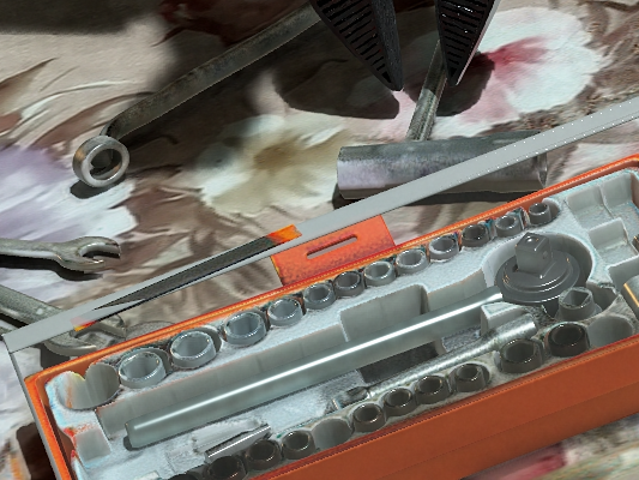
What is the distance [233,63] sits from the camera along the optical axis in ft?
3.509

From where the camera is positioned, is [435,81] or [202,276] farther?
[435,81]

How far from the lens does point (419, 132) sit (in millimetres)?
997

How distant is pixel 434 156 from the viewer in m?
0.967

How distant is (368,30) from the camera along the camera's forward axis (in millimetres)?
1004

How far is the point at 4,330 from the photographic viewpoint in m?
0.960

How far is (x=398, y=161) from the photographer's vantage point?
970 millimetres

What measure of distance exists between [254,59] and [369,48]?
7.9cm

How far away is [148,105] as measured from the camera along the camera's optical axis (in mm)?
1052

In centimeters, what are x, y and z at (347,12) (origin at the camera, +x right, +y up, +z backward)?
(1.1, 9.1, -100.3)

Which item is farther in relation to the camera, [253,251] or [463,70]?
[463,70]

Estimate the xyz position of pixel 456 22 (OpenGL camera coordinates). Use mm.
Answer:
(54, 86, -992)

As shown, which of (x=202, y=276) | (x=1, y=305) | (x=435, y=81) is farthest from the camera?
(x=435, y=81)

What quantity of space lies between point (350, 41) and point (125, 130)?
0.353ft

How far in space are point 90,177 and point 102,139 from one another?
16 millimetres

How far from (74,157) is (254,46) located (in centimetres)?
10.1

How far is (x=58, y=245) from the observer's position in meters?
0.994
